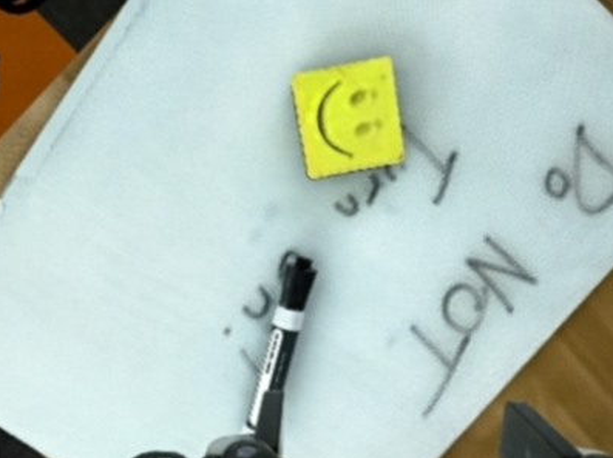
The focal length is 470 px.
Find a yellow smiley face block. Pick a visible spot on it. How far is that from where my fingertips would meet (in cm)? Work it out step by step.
Where the fingertips would meet: pixel (388, 413), depth ≈ 16.9 cm
Yellow smiley face block: pixel (349, 102), depth ≈ 23.5 cm
Forward = object depth - fingertip depth = 23.5 - 16.9 = 6.6 cm
Right of the fingertips ≈ -0.9 cm
Down from the fingertips ≈ -13.8 cm
Total distance = sqrt(forward^2 + right^2 + down^2) = sqrt(6.6^2 + (-0.9)^2 + (-13.8)^2) = 15.3 cm
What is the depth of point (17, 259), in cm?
26.7
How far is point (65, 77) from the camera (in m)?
0.25
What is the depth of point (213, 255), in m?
0.27
